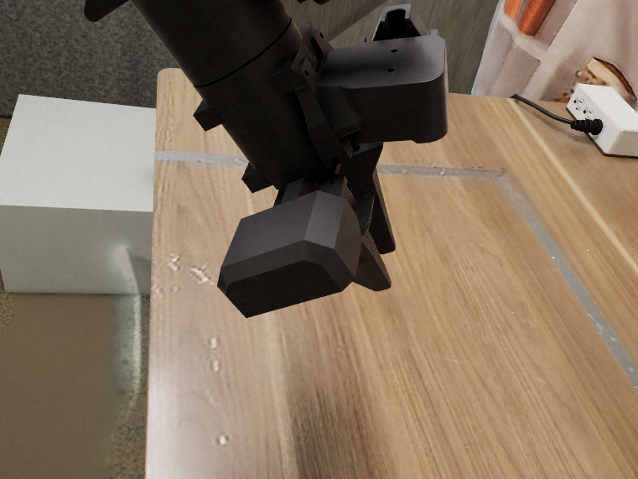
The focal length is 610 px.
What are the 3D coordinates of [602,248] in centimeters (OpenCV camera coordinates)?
(34.3, 1.1, 74.3)

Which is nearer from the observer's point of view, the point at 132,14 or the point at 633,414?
the point at 633,414

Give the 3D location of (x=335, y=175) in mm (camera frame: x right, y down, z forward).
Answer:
(8, -31, 302)

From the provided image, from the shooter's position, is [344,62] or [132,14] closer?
[344,62]

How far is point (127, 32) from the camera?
77.70 inches

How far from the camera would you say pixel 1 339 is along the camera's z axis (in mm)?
1479

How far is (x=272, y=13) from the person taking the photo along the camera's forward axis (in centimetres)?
27.0

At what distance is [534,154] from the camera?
2.893 ft

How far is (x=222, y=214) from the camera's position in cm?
66.0

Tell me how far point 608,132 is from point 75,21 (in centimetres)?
167.4

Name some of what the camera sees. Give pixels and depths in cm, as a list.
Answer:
- white power strip box (619, 123): 90.1 cm

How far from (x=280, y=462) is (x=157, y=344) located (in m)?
0.15

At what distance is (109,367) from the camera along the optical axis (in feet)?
4.85

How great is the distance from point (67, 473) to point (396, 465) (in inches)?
40.67

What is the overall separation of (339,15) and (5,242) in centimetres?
131.3

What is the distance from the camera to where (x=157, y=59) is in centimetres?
207.8

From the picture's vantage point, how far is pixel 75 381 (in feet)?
4.71

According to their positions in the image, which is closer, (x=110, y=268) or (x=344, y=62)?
(x=344, y=62)
